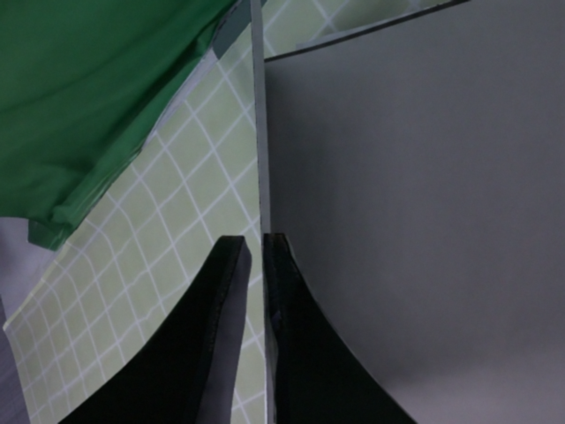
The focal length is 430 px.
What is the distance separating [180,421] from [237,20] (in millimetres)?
352

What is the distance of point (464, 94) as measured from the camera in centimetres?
21.3

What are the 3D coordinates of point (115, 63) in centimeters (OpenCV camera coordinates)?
(-14.6, -13.0, 37.8)

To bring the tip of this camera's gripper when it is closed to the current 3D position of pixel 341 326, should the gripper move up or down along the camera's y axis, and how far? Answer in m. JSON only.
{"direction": "down", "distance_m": 0.056}

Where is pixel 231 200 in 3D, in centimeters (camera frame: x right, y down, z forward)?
(-4.3, -0.9, 36.7)

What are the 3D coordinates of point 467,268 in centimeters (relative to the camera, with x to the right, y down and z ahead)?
(9.1, 2.8, 21.4)

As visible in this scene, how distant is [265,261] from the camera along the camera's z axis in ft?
0.323

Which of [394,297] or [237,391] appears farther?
[237,391]

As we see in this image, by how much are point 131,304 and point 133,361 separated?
411mm

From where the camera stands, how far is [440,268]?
22.3cm

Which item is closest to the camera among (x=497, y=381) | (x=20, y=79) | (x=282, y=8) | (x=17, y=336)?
(x=497, y=381)

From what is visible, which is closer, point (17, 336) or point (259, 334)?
point (259, 334)

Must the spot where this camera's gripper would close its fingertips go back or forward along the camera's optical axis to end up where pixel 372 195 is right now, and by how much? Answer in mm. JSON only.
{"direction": "forward", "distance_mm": 126}

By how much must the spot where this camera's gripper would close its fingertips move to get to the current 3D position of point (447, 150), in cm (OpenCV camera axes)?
(9.0, -4.3, 9.9)

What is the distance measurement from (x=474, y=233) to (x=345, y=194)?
75 millimetres

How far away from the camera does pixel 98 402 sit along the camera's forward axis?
0.065 meters

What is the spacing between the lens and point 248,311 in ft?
1.169

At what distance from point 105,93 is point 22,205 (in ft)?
0.640

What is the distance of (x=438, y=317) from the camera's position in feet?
0.735

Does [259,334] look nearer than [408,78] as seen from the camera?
No

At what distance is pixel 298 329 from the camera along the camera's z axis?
0.081 m

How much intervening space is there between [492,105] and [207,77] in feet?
0.812

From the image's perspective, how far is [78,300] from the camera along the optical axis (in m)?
0.525

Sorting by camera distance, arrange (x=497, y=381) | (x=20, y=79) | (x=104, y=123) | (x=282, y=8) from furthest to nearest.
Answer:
(x=104, y=123) → (x=20, y=79) → (x=282, y=8) → (x=497, y=381)

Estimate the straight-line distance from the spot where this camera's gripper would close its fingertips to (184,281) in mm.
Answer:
301

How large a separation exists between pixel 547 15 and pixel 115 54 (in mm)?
319

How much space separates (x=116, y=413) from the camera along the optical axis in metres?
0.063
